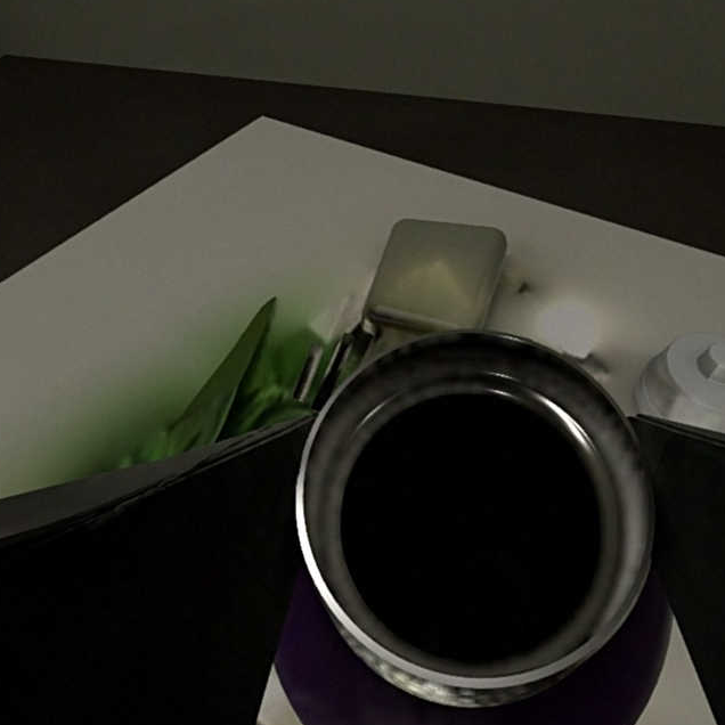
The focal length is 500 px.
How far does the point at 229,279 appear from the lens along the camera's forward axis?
0.62 metres

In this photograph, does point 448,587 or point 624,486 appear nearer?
point 624,486

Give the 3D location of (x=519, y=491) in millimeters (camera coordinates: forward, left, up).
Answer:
(179, -58, -46)

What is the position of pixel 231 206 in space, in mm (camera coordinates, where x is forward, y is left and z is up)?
(708, 173, 221)

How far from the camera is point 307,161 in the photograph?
757mm

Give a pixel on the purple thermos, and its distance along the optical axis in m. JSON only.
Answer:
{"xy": [483, 477], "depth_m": 0.186}

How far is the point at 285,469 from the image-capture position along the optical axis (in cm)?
8.3

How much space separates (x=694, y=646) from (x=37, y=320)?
686 mm

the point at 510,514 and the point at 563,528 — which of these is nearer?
the point at 563,528

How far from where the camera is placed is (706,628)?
0.219ft

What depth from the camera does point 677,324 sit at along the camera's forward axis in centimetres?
49.6

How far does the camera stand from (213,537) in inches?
2.43

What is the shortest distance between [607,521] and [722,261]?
620 millimetres

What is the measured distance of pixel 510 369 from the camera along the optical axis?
10.8 cm

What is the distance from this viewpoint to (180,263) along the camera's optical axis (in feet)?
2.13

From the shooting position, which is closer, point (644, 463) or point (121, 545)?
point (121, 545)

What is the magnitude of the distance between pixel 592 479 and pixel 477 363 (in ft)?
0.11

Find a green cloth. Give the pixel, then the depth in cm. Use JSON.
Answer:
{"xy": [208, 406], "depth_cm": 51.2}

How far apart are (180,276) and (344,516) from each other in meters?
0.54
